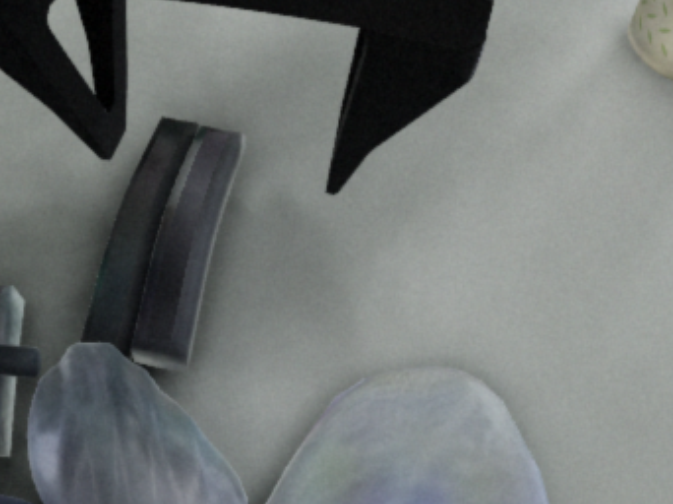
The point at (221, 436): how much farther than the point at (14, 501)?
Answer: about 1.5 inches
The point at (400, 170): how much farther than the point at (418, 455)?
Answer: about 2.7 inches
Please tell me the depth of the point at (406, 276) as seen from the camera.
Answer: about 9.3 inches
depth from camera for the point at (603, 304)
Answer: about 9.6 inches
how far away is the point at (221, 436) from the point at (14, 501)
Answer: about 2.8 inches
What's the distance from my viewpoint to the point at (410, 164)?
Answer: about 10.3 inches
